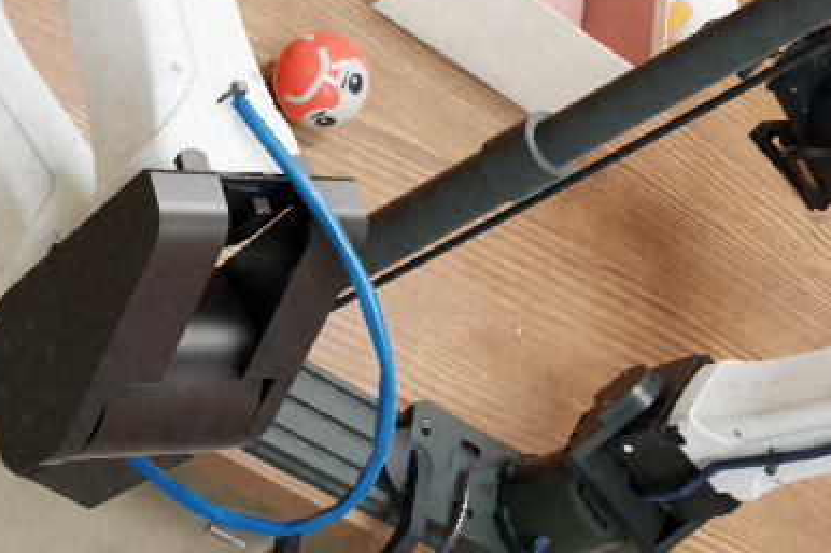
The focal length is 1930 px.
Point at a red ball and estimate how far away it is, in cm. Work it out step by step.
Pixel: (319, 61)
Edge pixels: (321, 30), (321, 129)
Size in pixels = 129 - 30 = 99 px
True size ≈ 6.0 cm
Distance from the camera = focal length * true size / size in pixels = 1930 * 6.0 / 99 = 117.0 cm
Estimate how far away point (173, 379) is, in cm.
67.0
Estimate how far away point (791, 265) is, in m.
1.496
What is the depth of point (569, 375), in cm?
126.8
